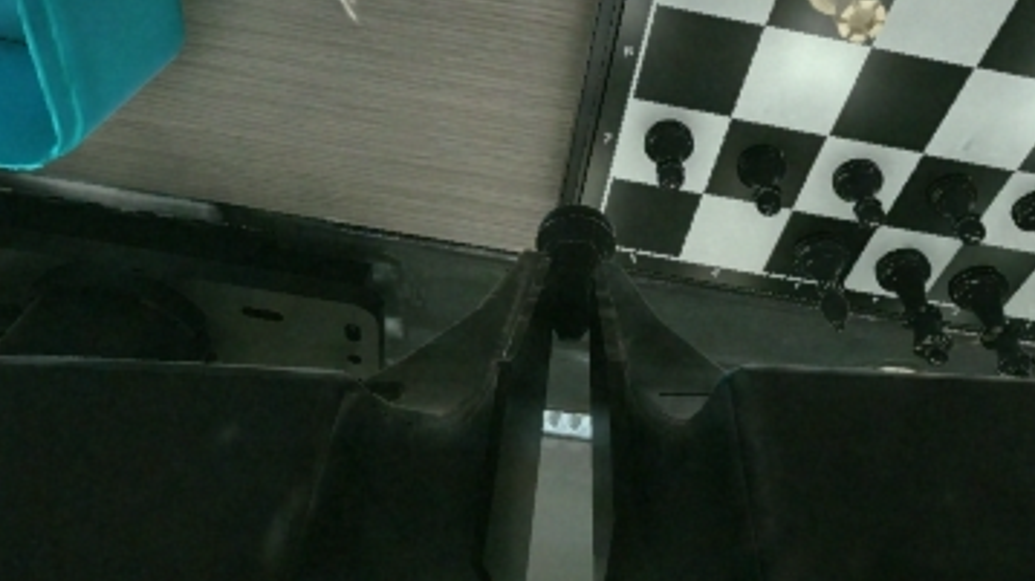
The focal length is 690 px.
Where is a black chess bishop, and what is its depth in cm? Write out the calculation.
Location: (816, 250)
Endpoints: (821, 231), (821, 314)
Apparent size = 314 − 231 = 83 px
Actual size ≈ 3.0 cm
Depth = focal length × actual size ÷ apparent size = 690 × 3.0 ÷ 83 = 24.9 cm
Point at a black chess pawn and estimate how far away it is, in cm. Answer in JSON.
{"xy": [756, 166], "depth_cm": 22.0}
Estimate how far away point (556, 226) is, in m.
0.147
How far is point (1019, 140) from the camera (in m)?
0.217
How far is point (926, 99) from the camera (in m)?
0.209
